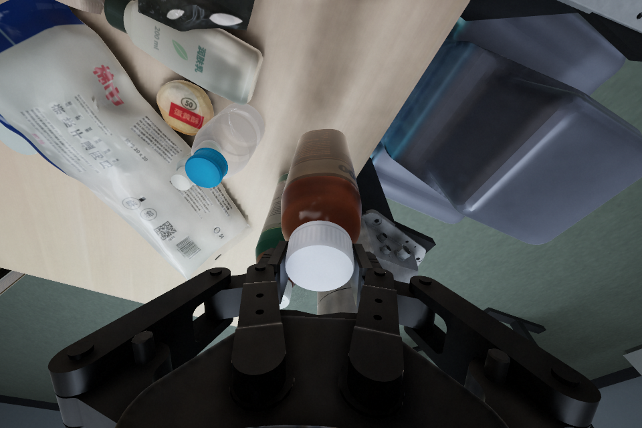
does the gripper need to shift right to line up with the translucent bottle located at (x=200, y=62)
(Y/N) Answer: N
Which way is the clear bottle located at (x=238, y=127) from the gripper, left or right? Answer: left
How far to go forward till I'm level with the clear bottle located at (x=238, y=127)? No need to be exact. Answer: roughly 5 inches
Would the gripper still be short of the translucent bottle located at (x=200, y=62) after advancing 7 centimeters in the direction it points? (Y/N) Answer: Y
